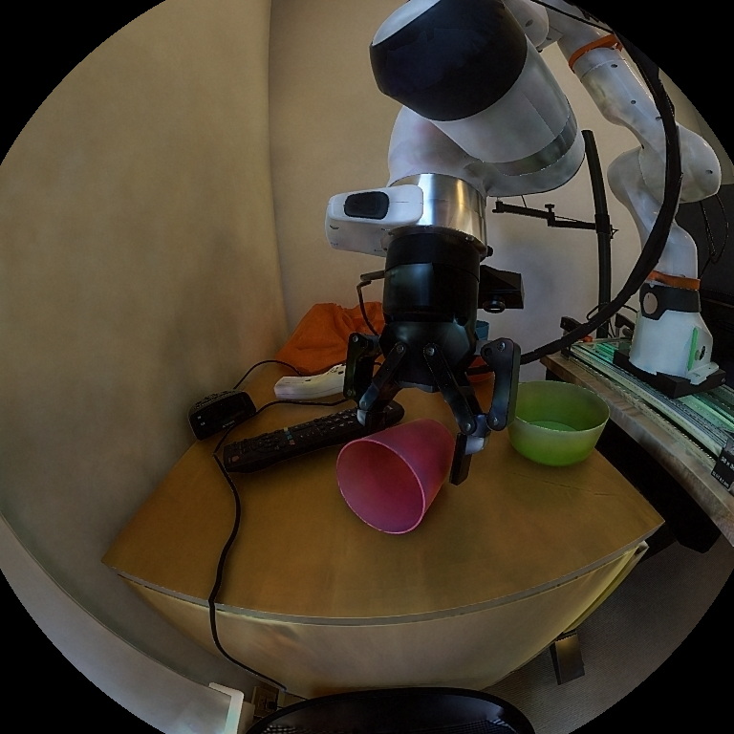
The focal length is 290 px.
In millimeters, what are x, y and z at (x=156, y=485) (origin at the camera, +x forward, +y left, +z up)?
(264, 255, -143)

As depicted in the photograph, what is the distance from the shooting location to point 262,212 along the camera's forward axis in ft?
2.336

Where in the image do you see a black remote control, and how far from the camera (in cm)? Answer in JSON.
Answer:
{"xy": [289, 444], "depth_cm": 28.4}

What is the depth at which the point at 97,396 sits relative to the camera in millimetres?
198

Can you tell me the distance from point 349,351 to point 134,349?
0.256 metres

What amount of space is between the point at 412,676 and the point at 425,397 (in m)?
0.400

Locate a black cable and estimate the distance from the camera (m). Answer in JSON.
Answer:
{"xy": [214, 592], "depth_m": 0.132}

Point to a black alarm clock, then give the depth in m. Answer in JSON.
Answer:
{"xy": [237, 407], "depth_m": 0.383}

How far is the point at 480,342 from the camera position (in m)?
0.186

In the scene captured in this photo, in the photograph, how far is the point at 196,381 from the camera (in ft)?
1.287

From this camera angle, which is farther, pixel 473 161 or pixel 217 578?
pixel 473 161

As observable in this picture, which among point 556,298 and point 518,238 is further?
point 556,298

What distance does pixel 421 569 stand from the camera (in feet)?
0.514

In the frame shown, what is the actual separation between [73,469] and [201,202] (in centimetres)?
45.7

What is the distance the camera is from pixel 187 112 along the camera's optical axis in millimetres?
290

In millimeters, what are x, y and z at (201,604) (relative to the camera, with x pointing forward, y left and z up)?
(140, 126, -180)

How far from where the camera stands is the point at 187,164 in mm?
334

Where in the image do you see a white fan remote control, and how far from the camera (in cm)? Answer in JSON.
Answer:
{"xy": [330, 384], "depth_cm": 42.1}

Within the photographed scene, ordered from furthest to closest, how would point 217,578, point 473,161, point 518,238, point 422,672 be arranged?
point 518,238 > point 422,672 > point 473,161 > point 217,578

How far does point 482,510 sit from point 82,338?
1.286ft

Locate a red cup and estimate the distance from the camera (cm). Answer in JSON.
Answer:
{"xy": [377, 477], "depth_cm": 23.8}

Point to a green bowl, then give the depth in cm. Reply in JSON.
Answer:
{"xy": [566, 439], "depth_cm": 20.0}

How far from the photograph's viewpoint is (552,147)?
121 millimetres
